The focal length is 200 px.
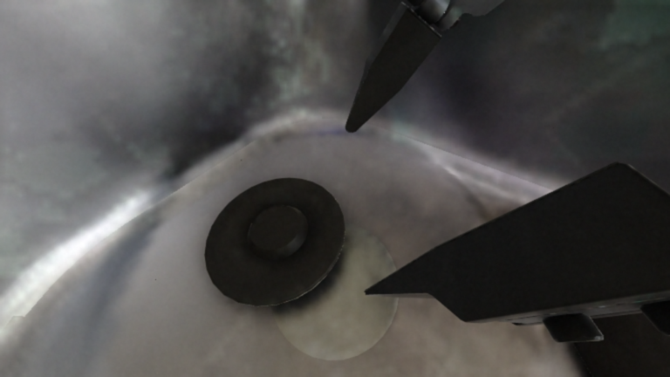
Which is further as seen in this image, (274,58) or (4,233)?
(274,58)

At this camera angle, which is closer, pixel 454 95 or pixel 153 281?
pixel 153 281

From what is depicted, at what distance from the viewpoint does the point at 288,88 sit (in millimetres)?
206

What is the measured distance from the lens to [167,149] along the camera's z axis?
16.0 centimetres

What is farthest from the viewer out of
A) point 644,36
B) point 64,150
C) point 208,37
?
point 208,37

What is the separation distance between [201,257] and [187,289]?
0.79 inches

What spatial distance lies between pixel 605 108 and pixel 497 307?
0.174 meters

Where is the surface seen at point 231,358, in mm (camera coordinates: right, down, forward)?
(-54, 88, 106)

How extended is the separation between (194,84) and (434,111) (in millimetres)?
196

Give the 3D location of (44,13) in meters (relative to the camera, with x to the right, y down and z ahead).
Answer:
(-0.146, -0.088, 0.103)

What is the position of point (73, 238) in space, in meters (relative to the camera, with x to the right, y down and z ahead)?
(-0.174, 0.033, 0.136)

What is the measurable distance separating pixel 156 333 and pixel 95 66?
0.159 metres

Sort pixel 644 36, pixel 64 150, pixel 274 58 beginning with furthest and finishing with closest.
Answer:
pixel 274 58 → pixel 64 150 → pixel 644 36

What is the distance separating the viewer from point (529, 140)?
14.8 centimetres

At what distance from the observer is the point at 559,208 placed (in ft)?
0.085

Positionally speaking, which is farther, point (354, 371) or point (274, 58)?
point (274, 58)

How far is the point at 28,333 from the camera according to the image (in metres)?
0.114

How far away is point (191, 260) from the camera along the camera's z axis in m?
0.140

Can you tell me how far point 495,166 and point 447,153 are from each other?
3.7 cm

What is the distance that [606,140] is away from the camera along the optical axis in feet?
0.410

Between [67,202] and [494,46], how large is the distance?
29.1cm

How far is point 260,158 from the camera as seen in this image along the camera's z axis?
20.5 cm

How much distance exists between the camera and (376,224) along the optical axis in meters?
0.151
